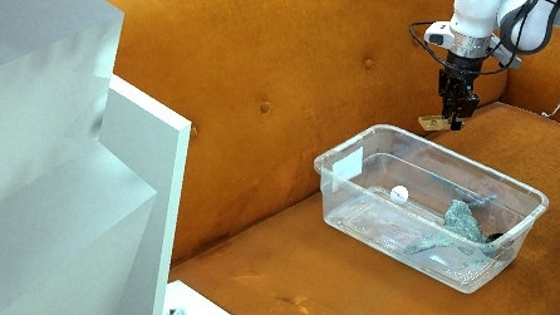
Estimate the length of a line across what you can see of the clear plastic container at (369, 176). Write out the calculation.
Real span ≈ 41.7 cm
Edge pixels: (323, 153), (519, 250)
Span in the image = sqrt((519 - 323)^2 + (250 - 153)^2) = 219 px
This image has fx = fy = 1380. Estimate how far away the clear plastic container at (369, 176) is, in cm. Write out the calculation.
Distance from the camera = focal length * real span / span in the image = 1380 * 41.7 / 219 = 262.8 cm
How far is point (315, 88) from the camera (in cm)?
278.2
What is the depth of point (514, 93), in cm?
335.9
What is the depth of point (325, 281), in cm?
253.3
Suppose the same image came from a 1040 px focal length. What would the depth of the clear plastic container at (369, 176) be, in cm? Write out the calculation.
Distance from the camera = focal length * real span / span in the image = 1040 * 41.7 / 219 = 198.0 cm
